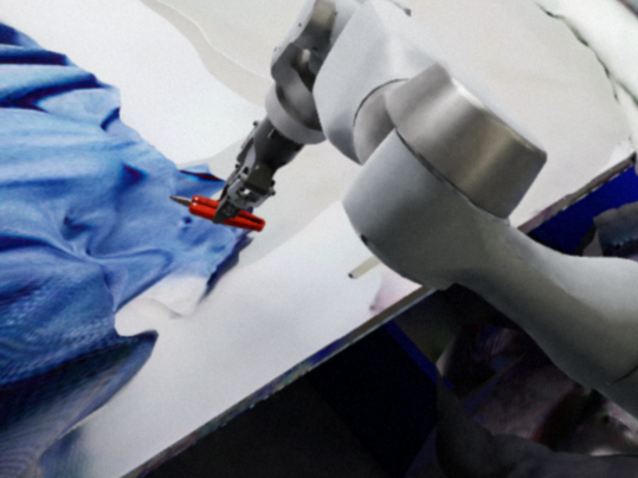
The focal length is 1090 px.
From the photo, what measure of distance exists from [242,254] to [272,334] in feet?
0.361

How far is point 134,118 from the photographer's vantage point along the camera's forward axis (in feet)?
4.536

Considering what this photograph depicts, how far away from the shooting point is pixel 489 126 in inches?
24.04

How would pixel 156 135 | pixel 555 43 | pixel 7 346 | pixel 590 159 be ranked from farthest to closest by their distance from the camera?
pixel 555 43 > pixel 590 159 > pixel 156 135 > pixel 7 346

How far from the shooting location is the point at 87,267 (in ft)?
3.650

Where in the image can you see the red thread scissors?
(210,210)

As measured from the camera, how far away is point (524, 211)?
1.420 m

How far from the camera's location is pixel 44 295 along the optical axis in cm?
109.1

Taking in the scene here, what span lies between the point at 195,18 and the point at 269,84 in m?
0.132

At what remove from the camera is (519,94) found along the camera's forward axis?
4.977 feet

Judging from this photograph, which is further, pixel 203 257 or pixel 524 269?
pixel 203 257

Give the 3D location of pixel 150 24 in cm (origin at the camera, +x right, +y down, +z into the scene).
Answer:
(-23.1, -29.5, 149.4)

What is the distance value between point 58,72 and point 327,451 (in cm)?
106.8

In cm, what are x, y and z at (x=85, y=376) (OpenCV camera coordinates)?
(-23.3, 13.8, 109.5)

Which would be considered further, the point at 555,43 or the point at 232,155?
the point at 555,43

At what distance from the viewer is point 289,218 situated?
1.326m

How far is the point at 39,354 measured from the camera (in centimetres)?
109.2

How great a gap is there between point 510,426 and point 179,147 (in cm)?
94.2
